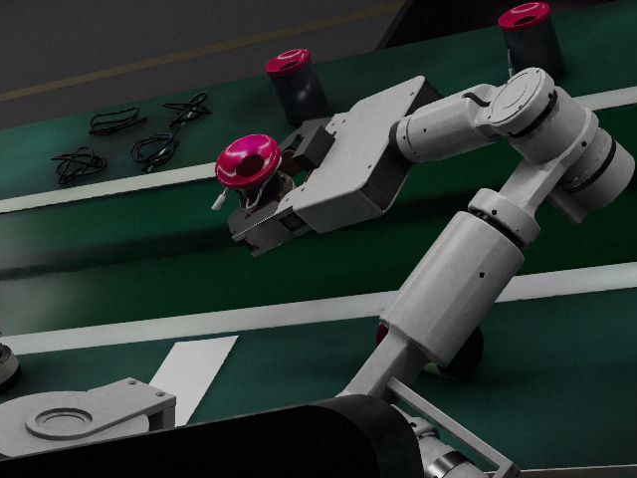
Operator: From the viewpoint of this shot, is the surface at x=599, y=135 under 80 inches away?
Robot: yes
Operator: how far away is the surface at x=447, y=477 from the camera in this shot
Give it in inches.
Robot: about 41.8 inches
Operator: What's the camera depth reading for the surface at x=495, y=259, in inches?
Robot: about 44.5 inches
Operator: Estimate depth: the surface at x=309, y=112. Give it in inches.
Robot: about 84.4 inches
